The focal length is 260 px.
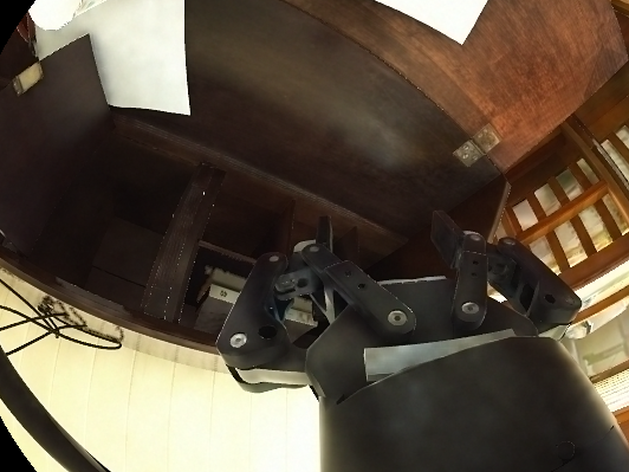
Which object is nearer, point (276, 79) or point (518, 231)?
point (276, 79)

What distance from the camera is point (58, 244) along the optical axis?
9.47 inches

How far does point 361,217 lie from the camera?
0.45 meters

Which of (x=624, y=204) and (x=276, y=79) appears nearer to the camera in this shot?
(x=276, y=79)

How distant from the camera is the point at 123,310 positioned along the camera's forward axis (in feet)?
0.66

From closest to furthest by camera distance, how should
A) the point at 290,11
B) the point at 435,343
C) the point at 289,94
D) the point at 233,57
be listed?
the point at 435,343 → the point at 290,11 → the point at 233,57 → the point at 289,94

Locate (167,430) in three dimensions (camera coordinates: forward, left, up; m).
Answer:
(0.345, 0.286, -0.362)

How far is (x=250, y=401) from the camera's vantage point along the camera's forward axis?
462 mm

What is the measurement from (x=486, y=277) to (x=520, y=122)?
0.33m

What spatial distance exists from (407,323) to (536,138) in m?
0.41

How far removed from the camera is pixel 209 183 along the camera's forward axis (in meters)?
0.34

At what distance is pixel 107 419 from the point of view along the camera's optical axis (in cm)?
29.0

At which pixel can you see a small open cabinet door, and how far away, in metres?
(65, 137), 0.195 metres

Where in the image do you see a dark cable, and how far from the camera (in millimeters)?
[114, 348], 268 millimeters

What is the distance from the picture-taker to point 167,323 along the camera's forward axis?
22.3 centimetres

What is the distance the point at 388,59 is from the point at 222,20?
18.2cm

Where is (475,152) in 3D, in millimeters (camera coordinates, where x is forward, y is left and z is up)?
(312, -230, 122)

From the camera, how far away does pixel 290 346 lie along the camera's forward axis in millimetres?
81
